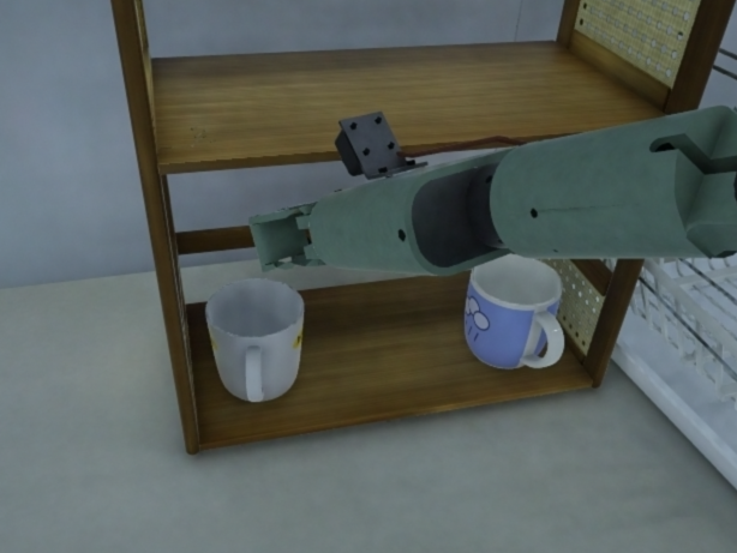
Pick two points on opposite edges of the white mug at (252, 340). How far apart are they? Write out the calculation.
Actual size ≈ 7.6 cm
Edges: (211, 340), (301, 340)
Size in pixels = 301 − 211 = 90 px
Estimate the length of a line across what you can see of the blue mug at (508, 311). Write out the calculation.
Actual size ≈ 8.5 cm
Edges: (464, 312), (556, 310)
Size in pixels = √((556 − 464)² + (312 − 310)²) = 92 px
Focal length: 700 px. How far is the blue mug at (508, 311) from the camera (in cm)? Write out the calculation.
Distance = focal length × actual size ÷ size in pixels = 700 × 8.5 ÷ 92 = 64.7 cm
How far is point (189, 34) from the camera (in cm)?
66.5
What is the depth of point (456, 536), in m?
0.542
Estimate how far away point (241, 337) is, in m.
0.566
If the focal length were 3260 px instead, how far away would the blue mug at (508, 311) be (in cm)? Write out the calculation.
Distance = focal length × actual size ÷ size in pixels = 3260 × 8.5 ÷ 92 = 301.2 cm
